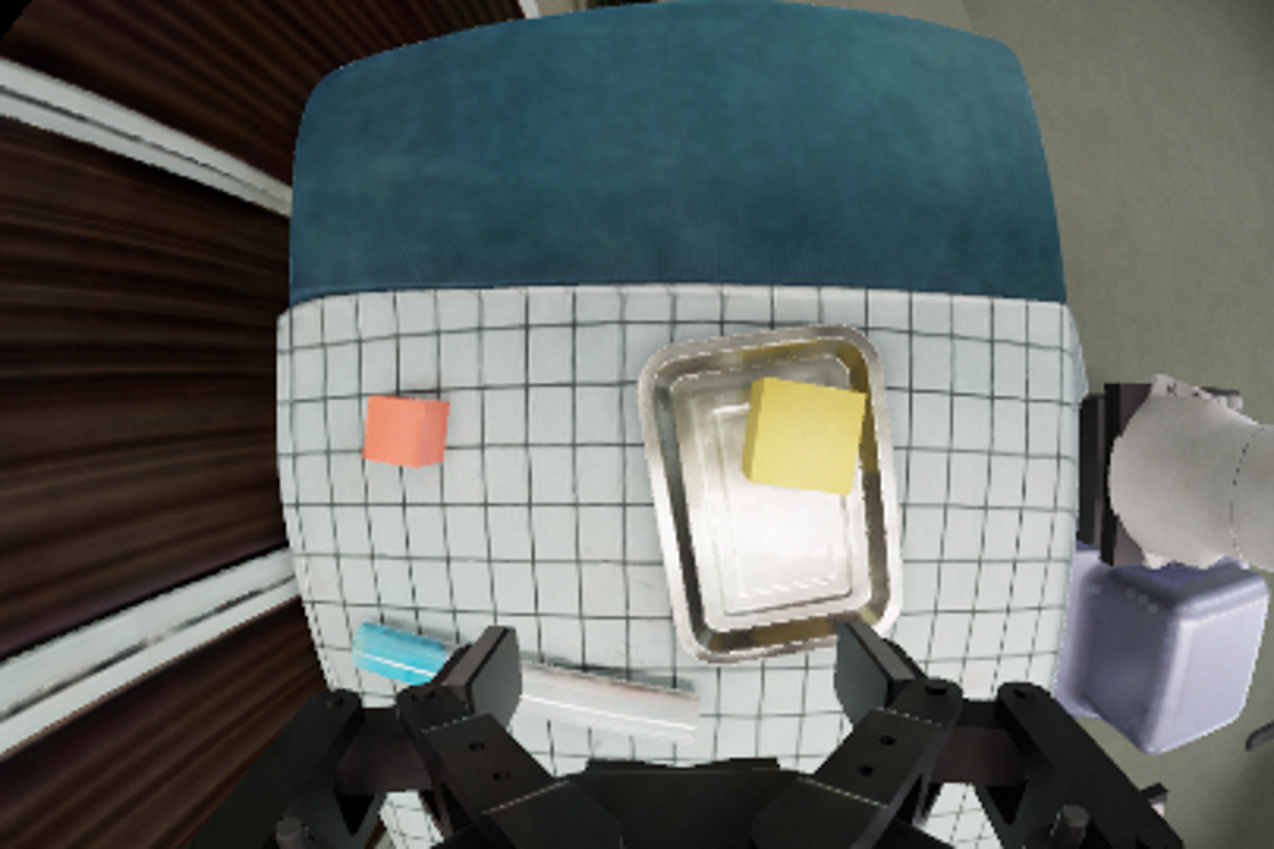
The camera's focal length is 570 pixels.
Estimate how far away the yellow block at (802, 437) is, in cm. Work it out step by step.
Physical size ~ 6.7 cm
Opposite edges: (795, 487), (810, 384)
Size in pixels = sqrt((810 - 795)**2 + (487 - 384)**2) = 104 px
Distance = focal length * physical size / size in pixels = 570 * 6.7 / 104 = 36.7 cm
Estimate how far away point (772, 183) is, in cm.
39.5
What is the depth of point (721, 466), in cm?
43.3
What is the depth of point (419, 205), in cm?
39.9
